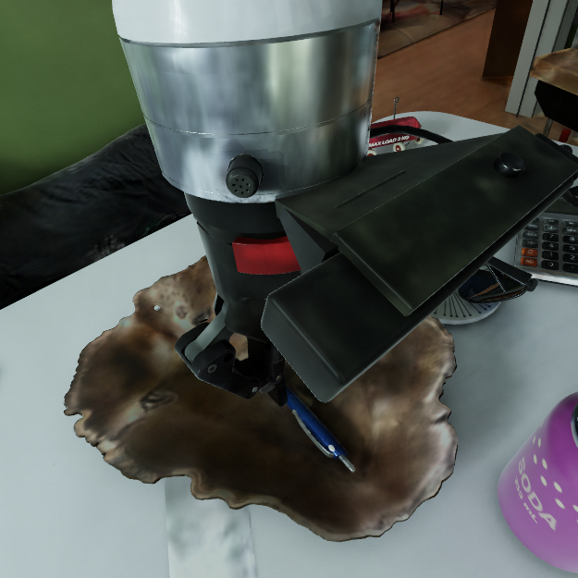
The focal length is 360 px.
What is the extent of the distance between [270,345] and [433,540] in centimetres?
17.1

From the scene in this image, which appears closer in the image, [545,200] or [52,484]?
[545,200]

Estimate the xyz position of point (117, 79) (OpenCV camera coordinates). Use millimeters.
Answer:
(-429, -526, 896)

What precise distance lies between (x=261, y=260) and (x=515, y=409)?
10.22 inches

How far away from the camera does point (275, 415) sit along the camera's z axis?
0.979 ft

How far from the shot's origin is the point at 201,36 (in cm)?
9.2

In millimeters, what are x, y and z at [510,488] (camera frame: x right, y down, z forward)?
(134, 121, 218)

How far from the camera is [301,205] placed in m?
0.12

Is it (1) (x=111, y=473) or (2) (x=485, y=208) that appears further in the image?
(1) (x=111, y=473)

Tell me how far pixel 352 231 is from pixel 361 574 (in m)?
0.24

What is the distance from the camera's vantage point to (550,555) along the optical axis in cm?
20.4

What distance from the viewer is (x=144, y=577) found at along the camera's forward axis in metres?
0.25

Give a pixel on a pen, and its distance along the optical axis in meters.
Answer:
(326,446), 0.266 meters

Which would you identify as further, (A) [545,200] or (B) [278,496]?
(B) [278,496]

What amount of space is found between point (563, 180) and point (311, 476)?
0.23 m

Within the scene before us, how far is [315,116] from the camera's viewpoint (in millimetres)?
108

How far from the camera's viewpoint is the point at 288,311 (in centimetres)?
8.5

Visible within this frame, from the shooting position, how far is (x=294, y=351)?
0.297 ft
